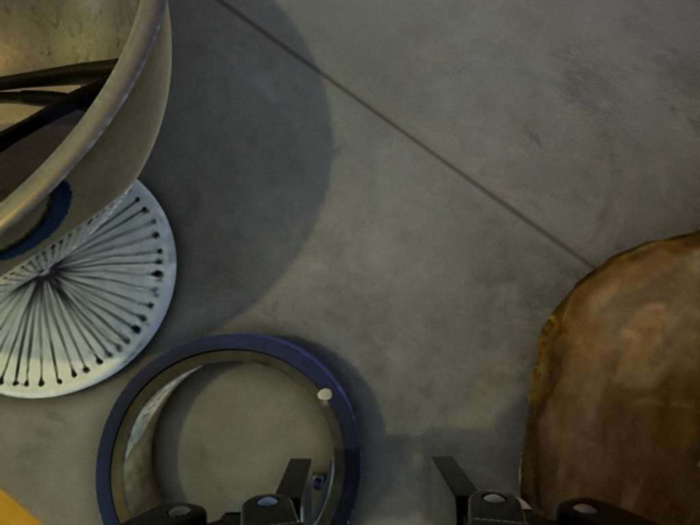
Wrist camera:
Operator: Am I right that pixel <472, 428> is closer to the camera than the blue tape roll at <132, 428>, or not? (yes/no)
Robot: No
Operator: Can you tell how far pixel <681, 348> is from the camera? Report lengths in cm. A rough figure will do.
Robot: 18
Operator: What depth does the camera see pixel <553, 7> at? Report lengths in cm. A rough figure will do.
Robot: 21
Operator: distance camera pixel <146, 299>
Report lengths in cm. A rough figure will do.
Robot: 19
Operator: How far is it from the blue tape roll at <132, 428> over to pixel <146, 299>? Report lengths in cm. A rough figure will do.
Robot: 5
Operator: Pixel <249, 209> vs pixel <328, 387>, which is nearer the lens?
Robot: pixel <328, 387>
Operator: Taking 30cm as the threshold, is pixel <361, 126> beyond it from the camera? (yes/no)
Robot: No
